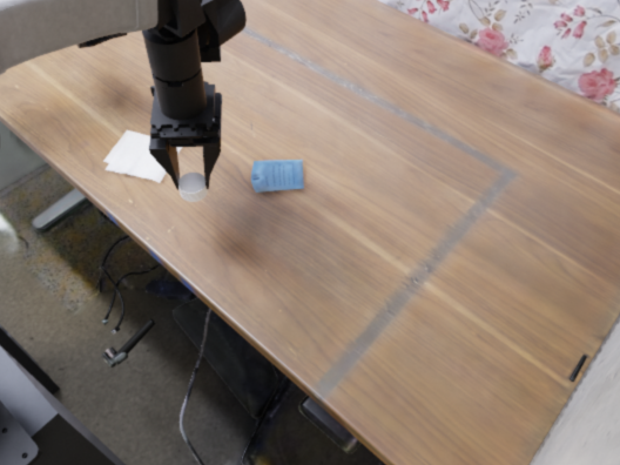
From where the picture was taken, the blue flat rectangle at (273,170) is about 841 mm away.
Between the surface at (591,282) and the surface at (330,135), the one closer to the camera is the surface at (591,282).
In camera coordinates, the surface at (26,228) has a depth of 1811 mm.
